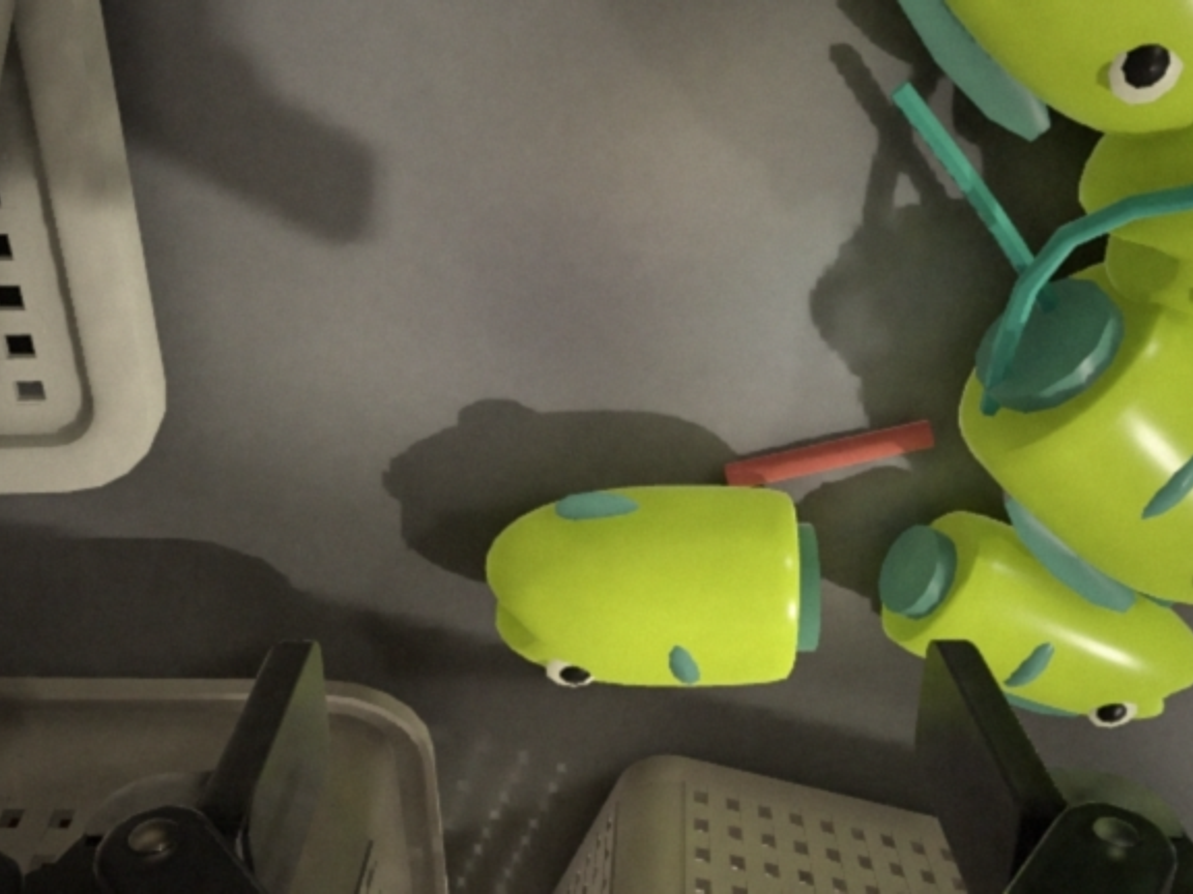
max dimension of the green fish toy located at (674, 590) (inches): 2.7
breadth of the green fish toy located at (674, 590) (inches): 1.7
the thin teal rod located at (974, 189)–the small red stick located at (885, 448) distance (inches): 2.5
